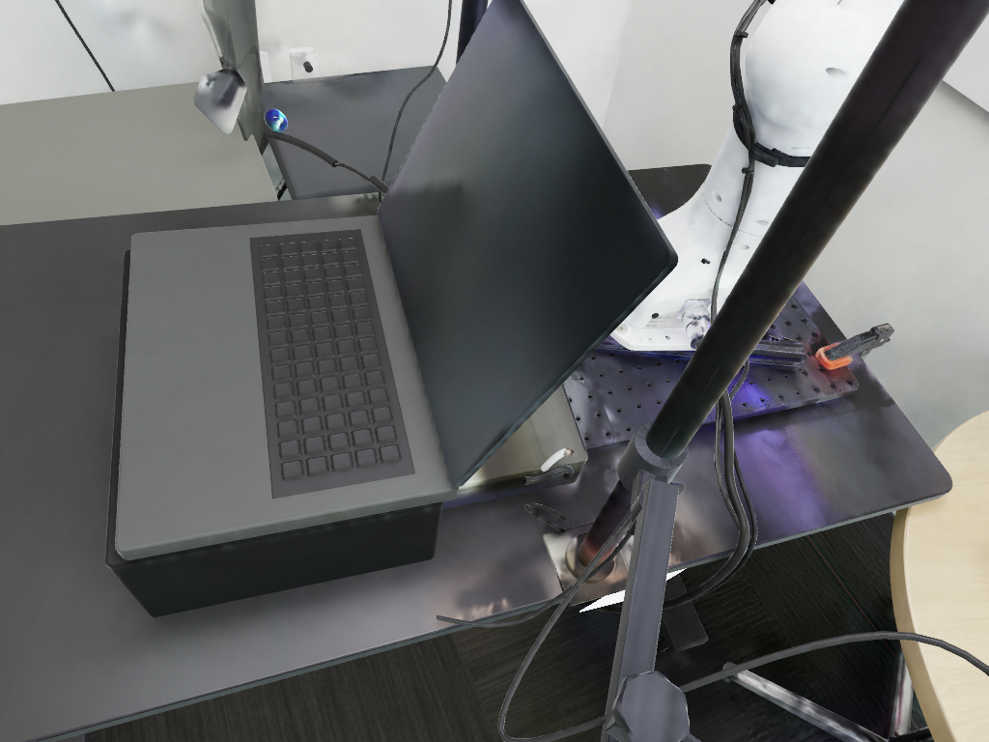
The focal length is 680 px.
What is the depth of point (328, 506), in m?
0.515
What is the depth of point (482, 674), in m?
1.243
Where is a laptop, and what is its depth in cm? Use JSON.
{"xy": [217, 414], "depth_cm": 55.0}
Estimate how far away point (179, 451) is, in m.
0.526
